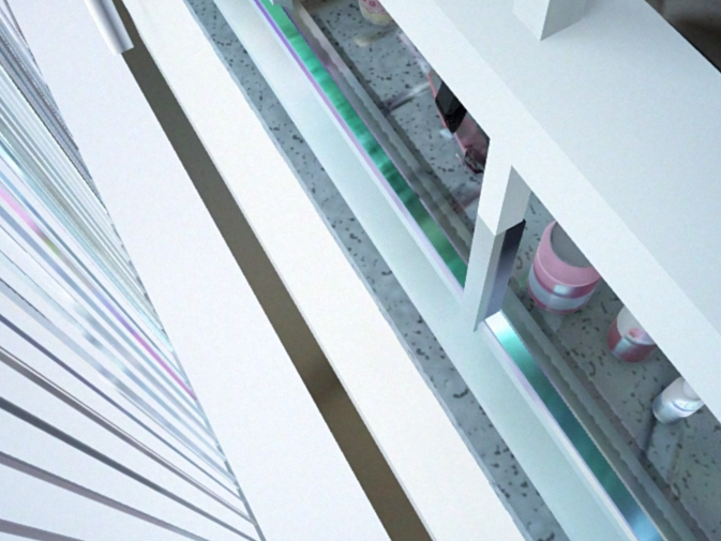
Length of the straight line joining point (x=676, y=400) and point (x=476, y=139), in centimetres? Use a full sentence.
=> As the crow flies, point (x=676, y=400) to point (x=476, y=139) is 36.2 centimetres.
How far away from the viewer does point (x=452, y=103) sit, in centimetres? Use a full sentence.
=> Along the camera's viewing axis, point (x=452, y=103) is 77.7 centimetres out.
How far does point (x=693, y=401) lie from the point of view of this shot, in centimetres? Use a full sentence.
=> The camera's distance to point (x=693, y=401) comes out to 66.5 centimetres.
Which one is closer up, point (x=635, y=333) or point (x=476, y=139)? Use a full sentence.
=> Of point (x=635, y=333) and point (x=476, y=139), the shallower in depth is point (x=635, y=333).
For this image, determine the depth of point (x=676, y=400). Use centimetres. Use a full sentence.
=> Relative to the camera, point (x=676, y=400) sits at a depth of 67.2 centimetres.
What's the depth to point (x=449, y=114), in centimetres? Use a full sentence.
=> In this image, the depth of point (x=449, y=114) is roughly 79.2 centimetres.
